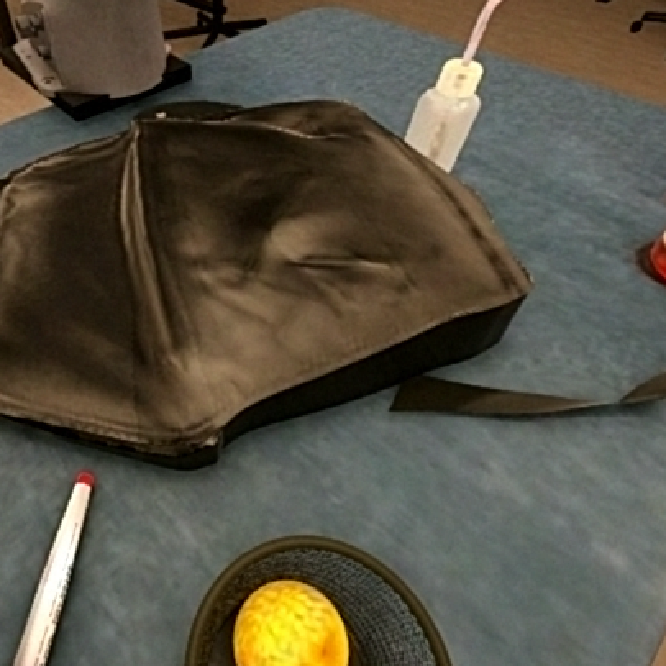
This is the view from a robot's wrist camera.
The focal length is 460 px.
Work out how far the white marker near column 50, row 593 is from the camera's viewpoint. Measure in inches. About 8 inches
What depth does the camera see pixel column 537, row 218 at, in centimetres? About 51 centimetres
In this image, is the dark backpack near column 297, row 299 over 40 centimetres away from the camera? No
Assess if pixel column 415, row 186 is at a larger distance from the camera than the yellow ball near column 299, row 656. Yes
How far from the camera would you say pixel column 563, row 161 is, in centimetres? About 59 centimetres
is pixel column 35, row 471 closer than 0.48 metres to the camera Yes
